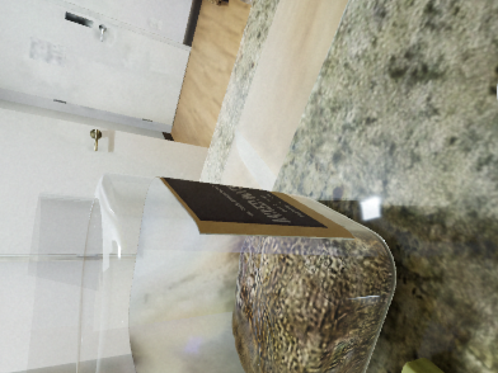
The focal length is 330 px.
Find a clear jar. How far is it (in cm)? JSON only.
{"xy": [154, 303], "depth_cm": 11.3}
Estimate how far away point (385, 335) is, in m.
0.198
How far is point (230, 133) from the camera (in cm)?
68.2
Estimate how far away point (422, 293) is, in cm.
18.1
